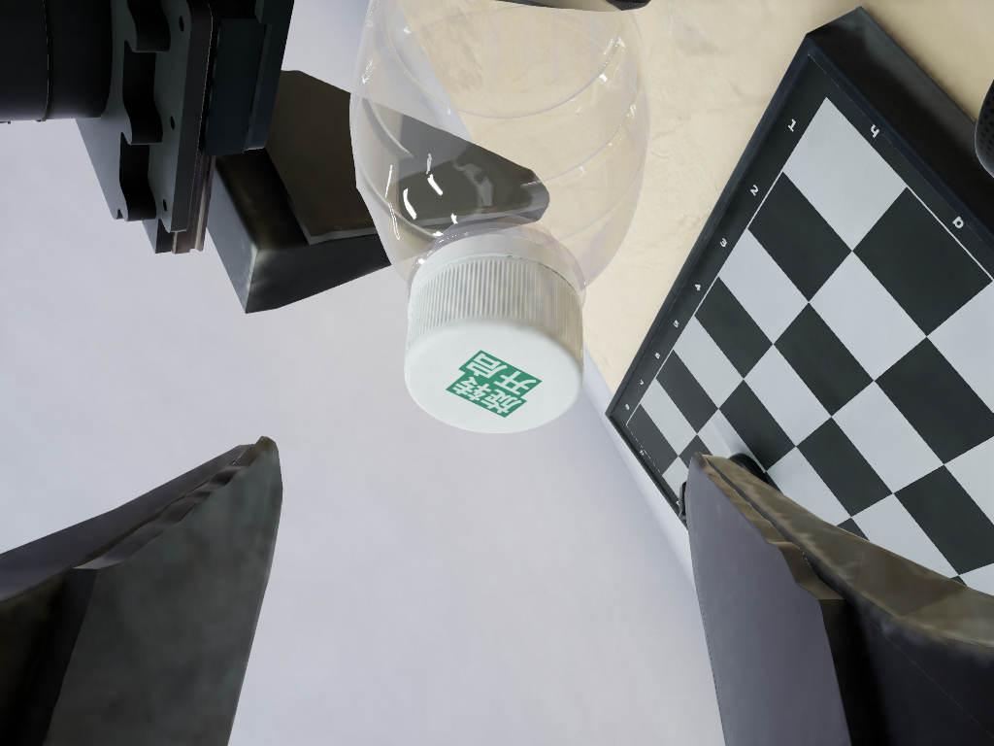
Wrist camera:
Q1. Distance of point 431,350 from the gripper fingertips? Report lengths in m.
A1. 0.016

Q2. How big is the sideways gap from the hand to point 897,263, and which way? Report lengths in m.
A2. 0.124 right

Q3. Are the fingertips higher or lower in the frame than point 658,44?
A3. lower

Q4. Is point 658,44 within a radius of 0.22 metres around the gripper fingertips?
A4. no

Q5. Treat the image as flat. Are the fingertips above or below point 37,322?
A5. below

